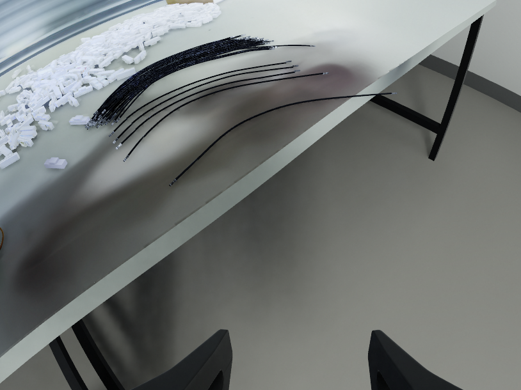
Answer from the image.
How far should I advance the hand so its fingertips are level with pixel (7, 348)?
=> 1.2 centimetres
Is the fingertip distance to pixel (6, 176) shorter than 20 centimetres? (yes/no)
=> no
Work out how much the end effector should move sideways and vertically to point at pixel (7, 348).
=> left by 20.9 centimetres; down by 7.6 centimetres
